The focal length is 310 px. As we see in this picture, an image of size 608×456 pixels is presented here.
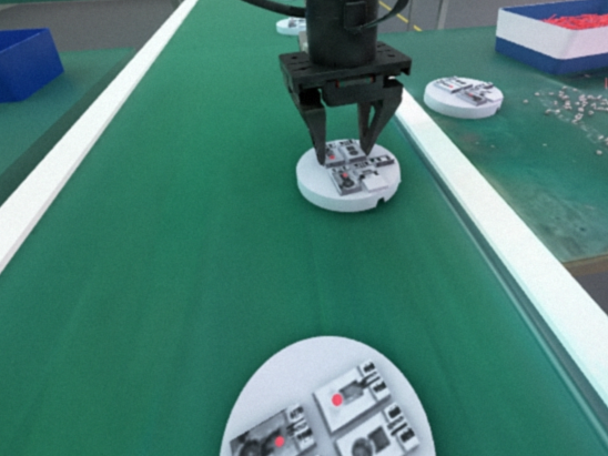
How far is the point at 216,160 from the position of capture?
1.209 ft

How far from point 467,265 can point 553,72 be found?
1.519ft

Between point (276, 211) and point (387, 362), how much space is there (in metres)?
0.168

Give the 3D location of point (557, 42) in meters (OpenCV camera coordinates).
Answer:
(0.406, -0.295, 0.426)

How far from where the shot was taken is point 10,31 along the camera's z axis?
56.4cm

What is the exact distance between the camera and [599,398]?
17.2 cm

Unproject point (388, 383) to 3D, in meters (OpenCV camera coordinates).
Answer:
(0.049, 0.085, 0.177)

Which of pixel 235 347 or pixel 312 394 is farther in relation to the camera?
pixel 235 347

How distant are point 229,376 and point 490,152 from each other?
33.9 cm

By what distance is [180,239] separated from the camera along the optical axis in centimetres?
28.8

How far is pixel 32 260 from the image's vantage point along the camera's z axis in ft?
0.942

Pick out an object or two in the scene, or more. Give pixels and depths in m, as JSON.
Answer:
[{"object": "white round disc", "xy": [345, 188], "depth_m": 0.276}]

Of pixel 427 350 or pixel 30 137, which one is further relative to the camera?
pixel 30 137

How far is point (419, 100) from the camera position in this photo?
427mm

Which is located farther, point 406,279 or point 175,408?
point 406,279

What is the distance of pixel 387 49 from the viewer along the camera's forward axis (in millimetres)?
250

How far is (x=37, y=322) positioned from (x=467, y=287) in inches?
12.35

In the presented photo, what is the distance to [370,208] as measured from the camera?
0.925 feet
